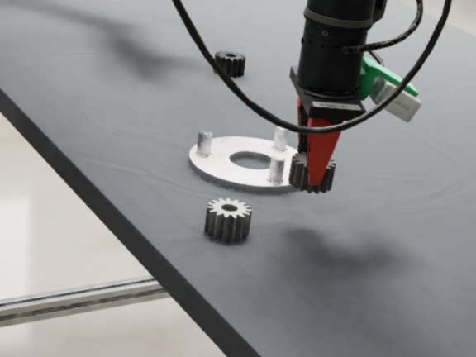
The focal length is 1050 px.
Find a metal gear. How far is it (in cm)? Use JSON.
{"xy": [234, 216], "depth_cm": 96.3}
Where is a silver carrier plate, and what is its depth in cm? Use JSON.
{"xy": [218, 170], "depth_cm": 110.0}
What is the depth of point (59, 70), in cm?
134.8
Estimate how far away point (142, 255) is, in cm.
96.3
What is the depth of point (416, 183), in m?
1.172
